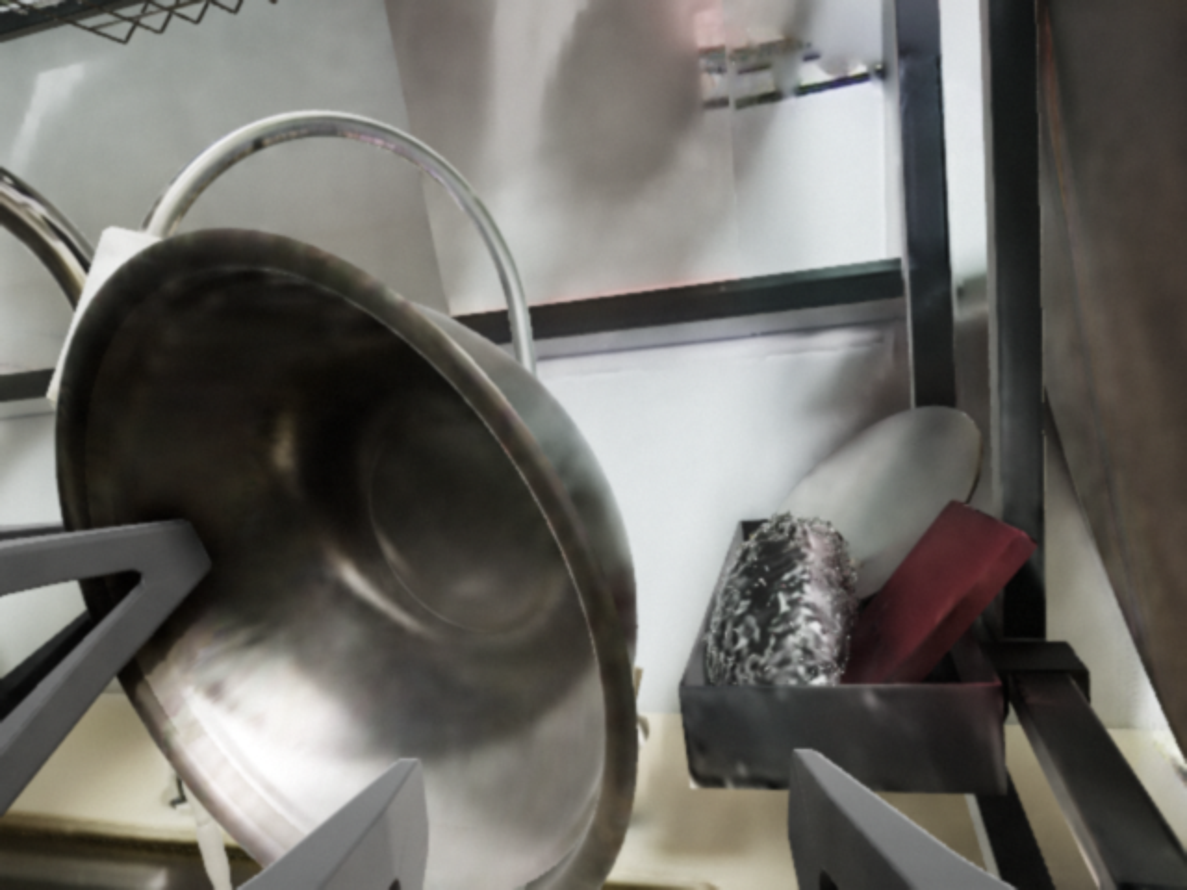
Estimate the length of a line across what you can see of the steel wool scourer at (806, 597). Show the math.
Actual size: about 4.9 cm
Opposite edges: (718, 597), (855, 597)
Size in the image = 855 - 718 = 137 px
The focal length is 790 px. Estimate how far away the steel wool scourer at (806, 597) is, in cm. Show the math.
Distance from the camera = focal length * actual size / size in the image = 790 * 4.9 / 137 = 28.3 cm
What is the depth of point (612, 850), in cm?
13.0
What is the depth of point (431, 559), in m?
0.21
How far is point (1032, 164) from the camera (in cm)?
23.5
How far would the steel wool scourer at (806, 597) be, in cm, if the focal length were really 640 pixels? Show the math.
Distance from the camera = focal length * actual size / size in the image = 640 * 4.9 / 137 = 22.9 cm
